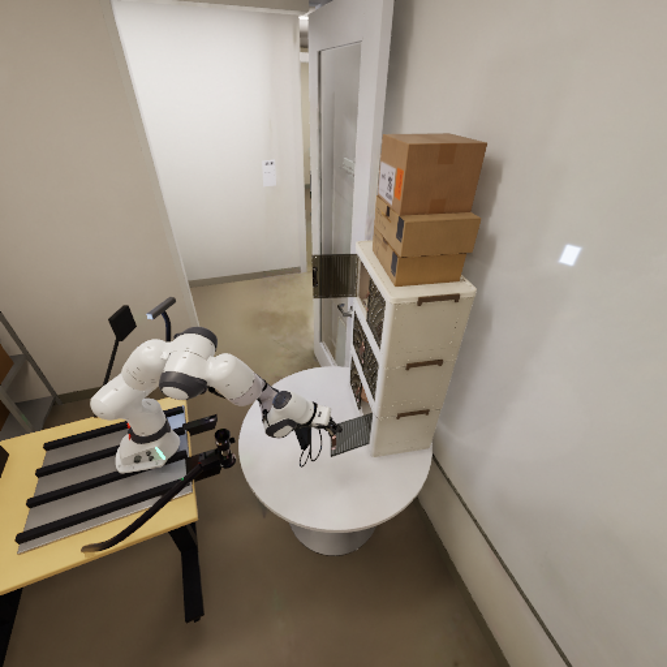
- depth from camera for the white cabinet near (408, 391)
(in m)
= 1.28
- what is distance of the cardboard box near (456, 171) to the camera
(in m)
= 0.96
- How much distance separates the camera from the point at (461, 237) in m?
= 1.02
